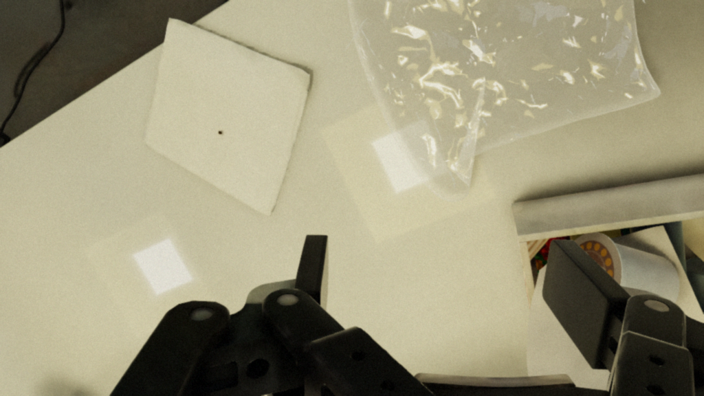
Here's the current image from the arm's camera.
Input: Would you say the surface at (167, 298) is behind the box at (631, 199), depth-wise, from the camera's view? True or false?
Output: true
Input: Would you say the surface at (614, 381) is behind the surface at (556, 132), depth-wise, from the camera's view? True or false?
Output: false
Input: What's the range from the camera to the surface at (97, 109)? A rough figure will do. Spell it out.
Output: sixteen inches
